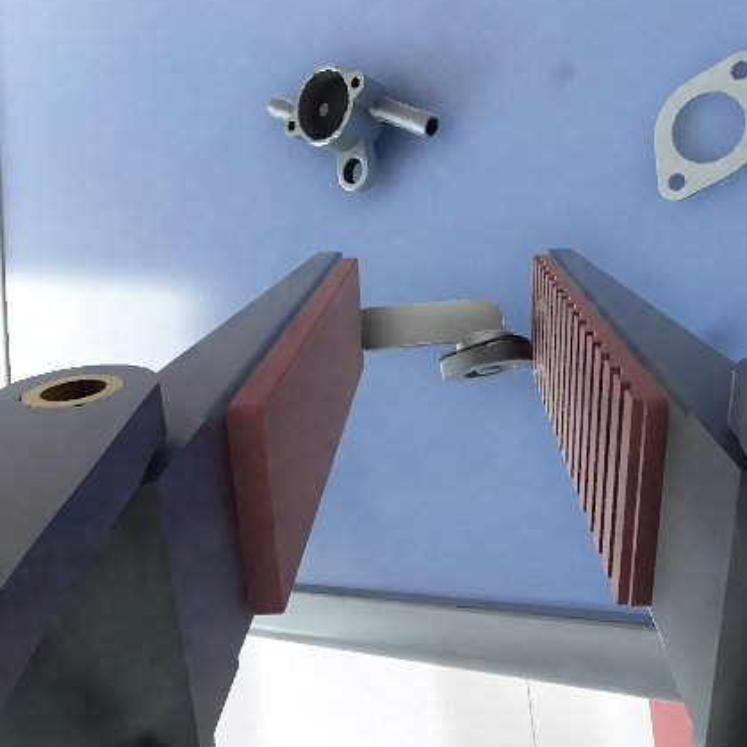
sideways move to the grey flat metal gasket - 0.053 metres to the right
wrist frame vert delta from the gripper axis to the grey flat metal gasket - 0.025 metres up
end effector approach offset of the grey flat metal gasket - 0.013 metres
